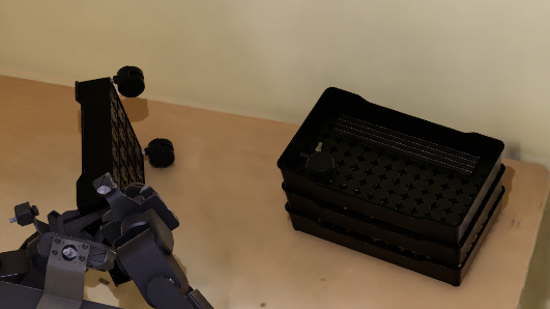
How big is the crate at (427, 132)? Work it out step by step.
Physical size ≈ 33.6 cm
Opposite edges: (297, 130), (485, 195)
Apparent size = √((485 - 297)² + (195 - 130)²) = 199 px
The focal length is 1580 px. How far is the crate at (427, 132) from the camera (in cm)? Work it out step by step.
Depth = focal length × physical size / apparent size = 1580 × 33.6 / 199 = 266.8 cm
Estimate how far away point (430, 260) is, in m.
2.557
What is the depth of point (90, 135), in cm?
254.1
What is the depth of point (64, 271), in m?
1.956
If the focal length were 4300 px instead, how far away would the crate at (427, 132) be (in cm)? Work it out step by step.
Depth = focal length × physical size / apparent size = 4300 × 33.6 / 199 = 726.0 cm
